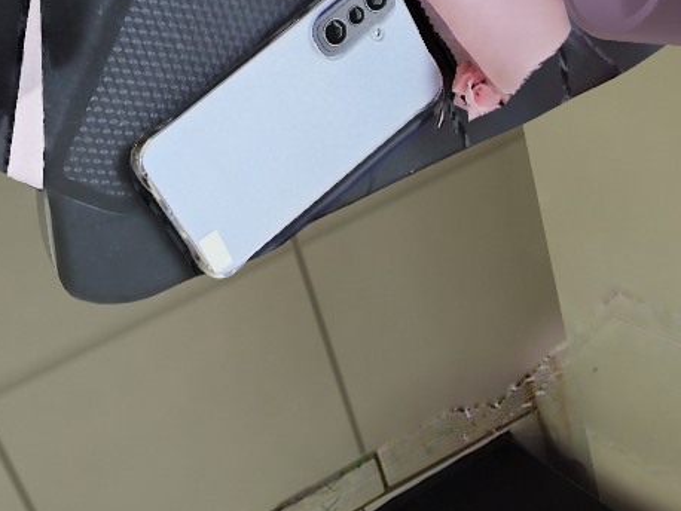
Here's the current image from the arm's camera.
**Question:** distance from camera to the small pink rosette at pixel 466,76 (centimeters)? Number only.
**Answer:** 56.2

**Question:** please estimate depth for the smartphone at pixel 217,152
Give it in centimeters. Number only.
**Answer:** 51.6

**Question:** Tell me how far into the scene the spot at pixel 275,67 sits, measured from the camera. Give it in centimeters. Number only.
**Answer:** 51.9

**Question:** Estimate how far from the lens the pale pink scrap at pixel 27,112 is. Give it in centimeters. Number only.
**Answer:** 47.3

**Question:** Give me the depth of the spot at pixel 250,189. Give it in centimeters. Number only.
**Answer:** 53.0

